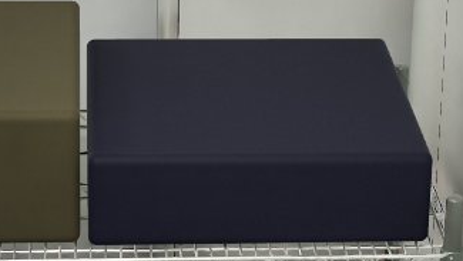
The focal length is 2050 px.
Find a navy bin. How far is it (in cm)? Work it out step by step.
Position in the image: (155, 106)
Endpoints: (86, 141), (425, 141)
Span in the image = 425 - 86 = 339 px
Physical span ≈ 45.6 cm
Depth = focal length · physical span / span in the image = 2050 · 45.6 / 339 = 275.8 cm
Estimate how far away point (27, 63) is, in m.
2.844
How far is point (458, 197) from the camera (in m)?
2.736
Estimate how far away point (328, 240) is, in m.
2.766
